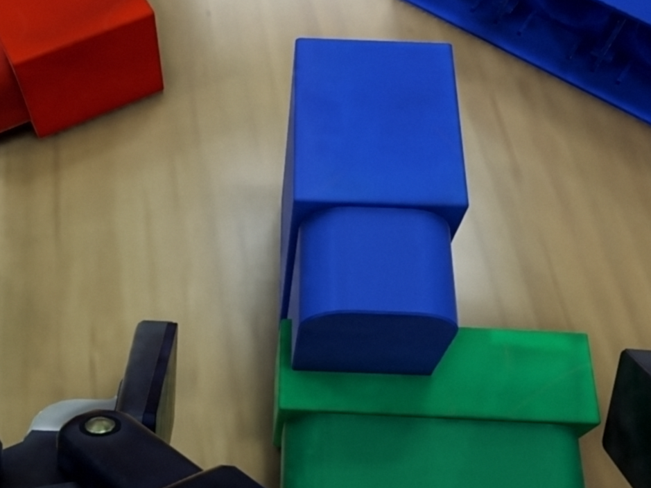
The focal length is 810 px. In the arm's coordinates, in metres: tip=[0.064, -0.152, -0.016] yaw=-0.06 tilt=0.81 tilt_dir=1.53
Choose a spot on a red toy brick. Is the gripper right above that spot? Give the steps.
Red toy brick: at (3, 12)
Going straight down, the gripper lands at: (375, 382)
Offset right in the image ≈ -0.096 m
Offset up in the image ≈ 0.083 m
Image right, in the arm's axes = (cos(yaw), sin(yaw)) = (cos(-0.06), sin(-0.06)) = (0.998, -0.060)
Image up, in the arm's axes = (-sin(yaw), cos(yaw)) = (0.060, 0.998)
Move = offset right · image right + offset up · image up = -0.096 · (0.998, -0.060) + 0.083 · (0.060, 0.998) = (-0.091, 0.089) m
New position = tip + move = (0.064, -0.152) + (-0.091, 0.089) = (-0.027, -0.063) m
Distance to move = √((-0.091)² + 0.089²) = 0.127 m
Lined up (within 0.02 m)? 0.127 ≥ 0.02, so no
